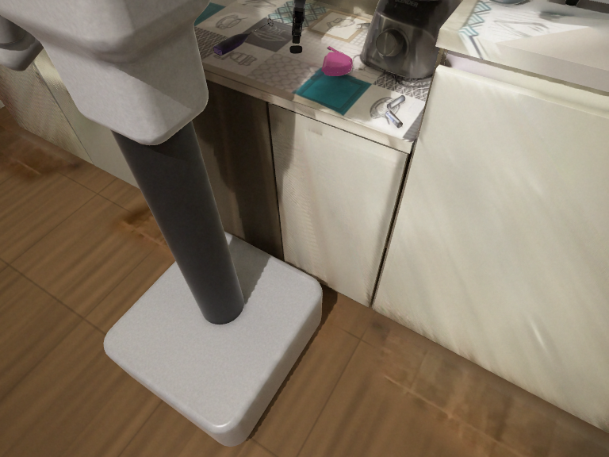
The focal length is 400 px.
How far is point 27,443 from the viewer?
3.934ft

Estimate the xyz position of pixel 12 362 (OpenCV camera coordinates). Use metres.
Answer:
(-0.996, 0.458, 1.350)

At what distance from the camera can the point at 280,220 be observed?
127.5 cm

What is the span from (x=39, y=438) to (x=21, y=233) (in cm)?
88.0

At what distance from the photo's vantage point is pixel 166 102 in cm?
55.8

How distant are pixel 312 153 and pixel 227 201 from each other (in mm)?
505

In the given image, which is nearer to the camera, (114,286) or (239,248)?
(239,248)

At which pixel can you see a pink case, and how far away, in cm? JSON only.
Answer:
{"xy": [332, 63], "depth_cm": 90.9}

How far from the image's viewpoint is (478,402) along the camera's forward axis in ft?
4.100

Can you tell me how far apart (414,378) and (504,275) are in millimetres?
569

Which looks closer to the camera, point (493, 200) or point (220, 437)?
point (493, 200)

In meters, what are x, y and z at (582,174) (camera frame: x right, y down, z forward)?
(0.444, -0.087, 0.632)

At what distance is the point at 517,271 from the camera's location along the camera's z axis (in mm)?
859

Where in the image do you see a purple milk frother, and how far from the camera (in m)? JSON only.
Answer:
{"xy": [241, 38], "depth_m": 0.996}

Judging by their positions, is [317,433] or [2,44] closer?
[2,44]

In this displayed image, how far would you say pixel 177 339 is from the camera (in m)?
1.127

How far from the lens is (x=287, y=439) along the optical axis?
3.916 ft

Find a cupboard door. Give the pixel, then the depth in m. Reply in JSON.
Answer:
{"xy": [24, 103], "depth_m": 1.732}

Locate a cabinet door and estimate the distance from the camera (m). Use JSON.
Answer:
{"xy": [341, 196], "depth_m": 1.010}

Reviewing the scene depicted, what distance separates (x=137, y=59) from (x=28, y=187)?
1.752 m

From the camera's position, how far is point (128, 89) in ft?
1.672
